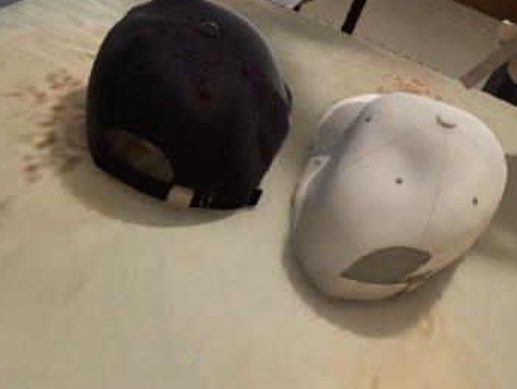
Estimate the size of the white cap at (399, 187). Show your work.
Real size: about 15.8 cm
Edge pixels: (359, 299), (431, 100)
Apparent size = sqrt((431 - 359)^2 + (299 - 100)^2) = 212 px
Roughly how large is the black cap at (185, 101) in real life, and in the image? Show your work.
Real size: about 16.1 cm
Edge pixels: (94, 61), (282, 143)
Apparent size = sqrt((282 - 94)^2 + (143 - 61)^2) = 205 px
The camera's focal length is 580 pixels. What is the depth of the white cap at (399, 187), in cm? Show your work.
Distance from the camera = focal length * real size / apparent size = 580 * 15.8 / 212 = 43.2 cm
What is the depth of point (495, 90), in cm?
111.2
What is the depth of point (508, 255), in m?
0.527
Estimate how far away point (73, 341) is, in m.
0.329
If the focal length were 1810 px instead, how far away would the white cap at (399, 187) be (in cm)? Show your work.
Distance from the camera = focal length * real size / apparent size = 1810 * 15.8 / 212 = 134.9 cm
